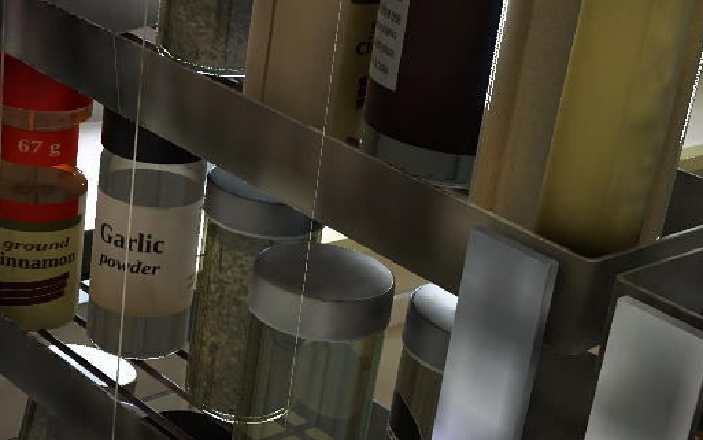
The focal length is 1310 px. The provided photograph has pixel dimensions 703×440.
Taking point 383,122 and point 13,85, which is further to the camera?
point 13,85

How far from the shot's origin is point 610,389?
29.5cm

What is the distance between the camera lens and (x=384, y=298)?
39.3cm

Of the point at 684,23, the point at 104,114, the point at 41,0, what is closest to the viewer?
the point at 684,23

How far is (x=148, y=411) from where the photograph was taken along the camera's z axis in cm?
48.7

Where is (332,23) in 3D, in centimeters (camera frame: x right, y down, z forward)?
(-0.6, -5.9, 39.7)

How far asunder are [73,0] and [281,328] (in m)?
0.167

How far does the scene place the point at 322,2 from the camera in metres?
0.394

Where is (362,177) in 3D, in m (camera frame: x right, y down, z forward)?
(0.003, -0.011, 0.349)

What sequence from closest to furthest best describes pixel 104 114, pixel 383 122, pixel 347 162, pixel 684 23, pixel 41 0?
pixel 684 23
pixel 347 162
pixel 383 122
pixel 41 0
pixel 104 114

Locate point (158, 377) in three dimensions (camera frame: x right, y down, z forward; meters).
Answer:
(-0.075, 0.062, 0.512)

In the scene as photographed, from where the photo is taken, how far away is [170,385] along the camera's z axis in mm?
507

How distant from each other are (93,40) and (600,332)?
20.2 centimetres

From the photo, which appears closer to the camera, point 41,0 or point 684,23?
point 684,23

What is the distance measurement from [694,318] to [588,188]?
1.65 inches

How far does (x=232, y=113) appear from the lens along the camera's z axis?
15.11 inches

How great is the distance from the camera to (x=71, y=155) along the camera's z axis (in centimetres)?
51.9

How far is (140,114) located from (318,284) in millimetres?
82

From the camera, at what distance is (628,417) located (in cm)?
29.2

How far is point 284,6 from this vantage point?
15.66 inches

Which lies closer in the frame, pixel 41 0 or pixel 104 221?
pixel 41 0

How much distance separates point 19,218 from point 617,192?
0.282 m

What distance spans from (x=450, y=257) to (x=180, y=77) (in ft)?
0.378
